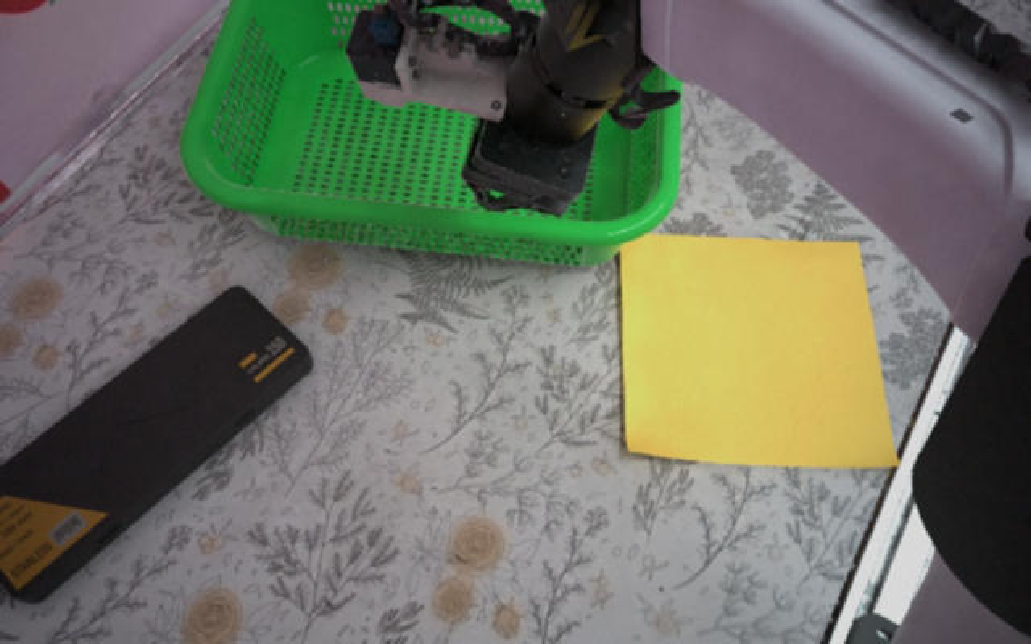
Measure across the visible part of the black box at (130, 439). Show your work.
True span ~ 9.4 cm
Opposite edges: (92, 394), (173, 489)
Span in pixels = sqrt((173 - 92)**2 + (489 - 394)**2) = 125 px
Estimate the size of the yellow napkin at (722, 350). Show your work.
True span ~ 20.0 cm
Opposite edges: (623, 347), (877, 355)
Span in pixels = sqrt((877 - 623)**2 + (355 - 347)**2) = 254 px
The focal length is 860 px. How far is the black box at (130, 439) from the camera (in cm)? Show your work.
Distance = focal length * true span / span in pixels = 860 * 9.4 / 125 = 64.7 cm
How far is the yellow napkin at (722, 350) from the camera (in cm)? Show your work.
Distance = focal length * true span / span in pixels = 860 * 20.0 / 254 = 67.7 cm
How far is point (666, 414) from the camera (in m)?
0.65
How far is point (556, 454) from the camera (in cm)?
63.8
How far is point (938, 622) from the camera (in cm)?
33.1
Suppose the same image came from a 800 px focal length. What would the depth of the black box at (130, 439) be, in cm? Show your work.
Distance = focal length * true span / span in pixels = 800 * 9.4 / 125 = 60.2 cm
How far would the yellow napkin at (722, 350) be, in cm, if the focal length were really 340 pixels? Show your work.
Distance = focal length * true span / span in pixels = 340 * 20.0 / 254 = 26.8 cm
